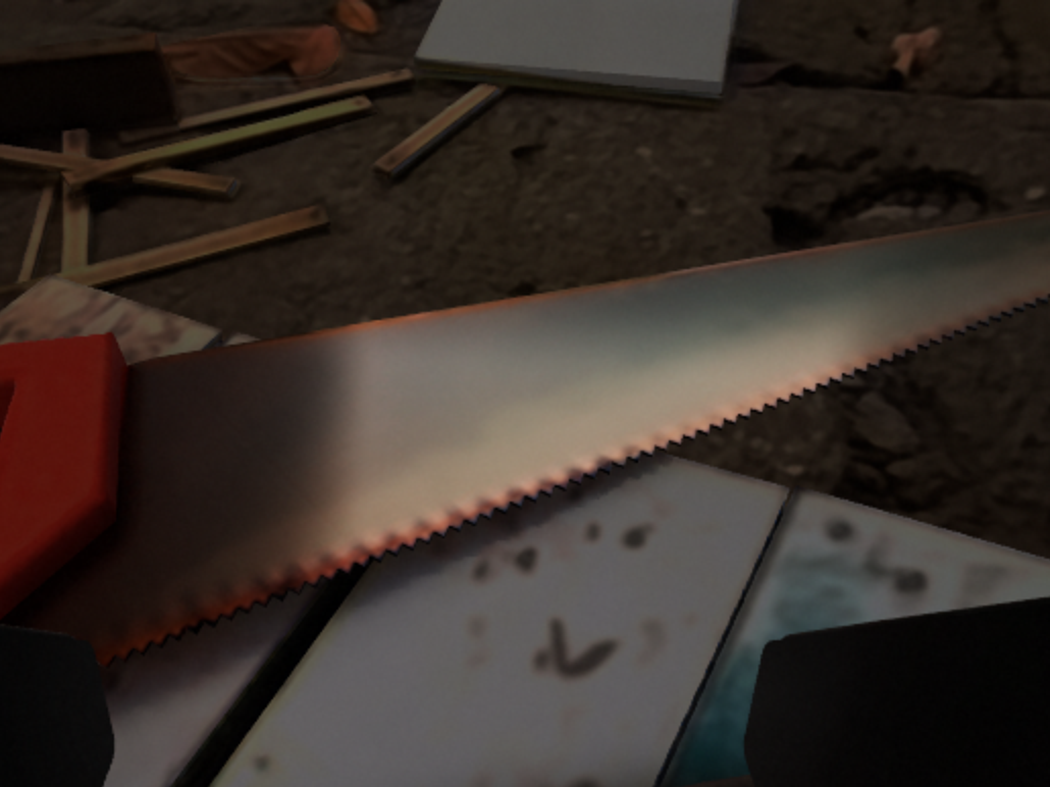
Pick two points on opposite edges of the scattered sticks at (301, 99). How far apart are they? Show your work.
True span: about 21.8 cm
Edge pixels: (179, 126), (413, 76)
Span in pixels = sqrt((413 - 179)^2 + (126 - 76)^2) = 239 px
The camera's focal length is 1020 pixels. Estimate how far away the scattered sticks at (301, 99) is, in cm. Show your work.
Distance = focal length * true span / span in pixels = 1020 * 21.8 / 239 = 93.0 cm
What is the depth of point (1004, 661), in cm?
4.5
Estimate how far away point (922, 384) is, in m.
0.728
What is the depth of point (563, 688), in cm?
21.3
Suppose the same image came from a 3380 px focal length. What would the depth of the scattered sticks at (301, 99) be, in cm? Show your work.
Distance = focal length * true span / span in pixels = 3380 * 21.8 / 239 = 308.3 cm
